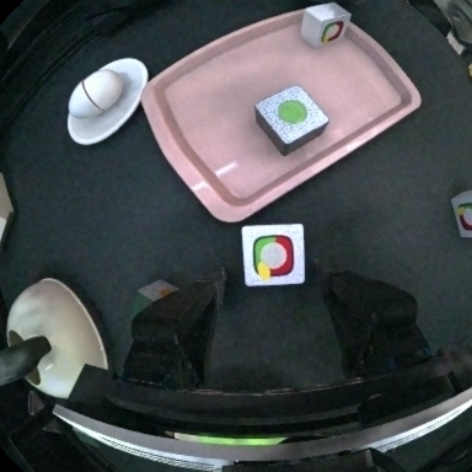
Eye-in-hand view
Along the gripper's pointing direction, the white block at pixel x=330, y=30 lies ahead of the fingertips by 76mm.
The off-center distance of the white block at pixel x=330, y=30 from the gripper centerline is 53mm right.
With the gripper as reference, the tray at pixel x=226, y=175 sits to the left.
